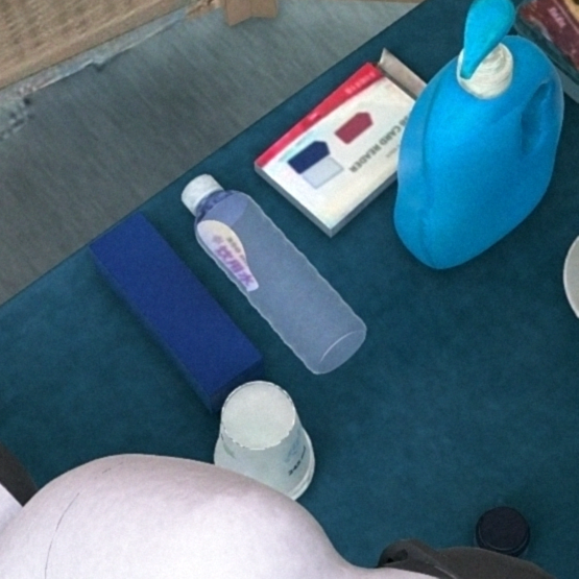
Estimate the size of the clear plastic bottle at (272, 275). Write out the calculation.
Physical size ≈ 16.8 cm
Edges: (203, 199), (348, 358)
Size in the image = √((348 − 203)² + (358 − 199)²) = 215 px
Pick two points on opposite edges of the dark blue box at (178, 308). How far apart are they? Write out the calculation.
Physical size ≈ 5.9 cm
Edges: (148, 333), (205, 288)
Size in the image = √((205 − 148)² + (333 − 288)²) = 73 px
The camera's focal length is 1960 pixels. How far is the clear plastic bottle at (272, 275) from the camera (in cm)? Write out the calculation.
Depth = focal length × physical size / size in the image = 1960 × 16.8 / 215 = 153.2 cm
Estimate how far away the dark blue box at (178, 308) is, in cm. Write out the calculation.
Depth = focal length × physical size / size in the image = 1960 × 5.9 / 73 = 158.4 cm
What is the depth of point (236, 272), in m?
1.514
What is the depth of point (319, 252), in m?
1.565
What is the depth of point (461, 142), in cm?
138.1
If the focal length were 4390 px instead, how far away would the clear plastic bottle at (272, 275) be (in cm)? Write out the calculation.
Depth = focal length × physical size / size in the image = 4390 × 16.8 / 215 = 343.0 cm
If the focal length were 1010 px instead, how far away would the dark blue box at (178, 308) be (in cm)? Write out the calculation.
Depth = focal length × physical size / size in the image = 1010 × 5.9 / 73 = 81.6 cm
